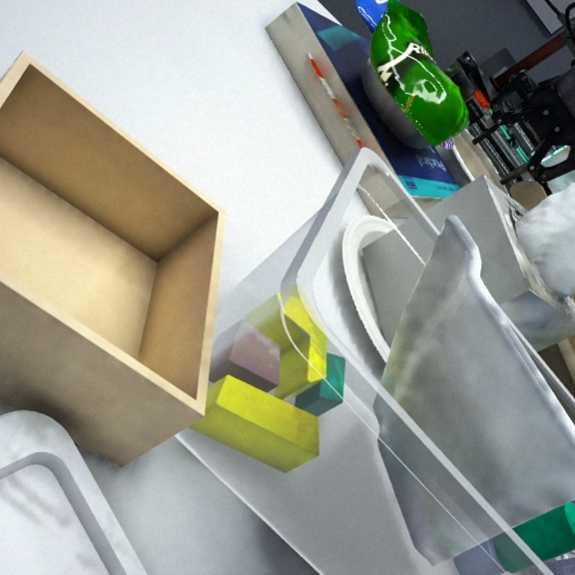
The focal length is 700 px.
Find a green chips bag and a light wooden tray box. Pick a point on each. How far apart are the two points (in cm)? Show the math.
Green chips bag: pixel (432, 104), depth ≈ 68.6 cm
Light wooden tray box: pixel (27, 227), depth ≈ 34.9 cm
Offset in the image plane ≈ 28.6 cm
Depth offset = 68.6 - 34.9 = 33.7 cm
Straight-line distance = √(offset in the image plane² + depth offset²) = √(28.6² + 33.7²) = 44.2 cm
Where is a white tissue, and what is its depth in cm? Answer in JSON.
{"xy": [562, 233], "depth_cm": 55.8}
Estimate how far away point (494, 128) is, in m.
0.890
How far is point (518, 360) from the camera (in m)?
0.264
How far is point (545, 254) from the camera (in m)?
0.565
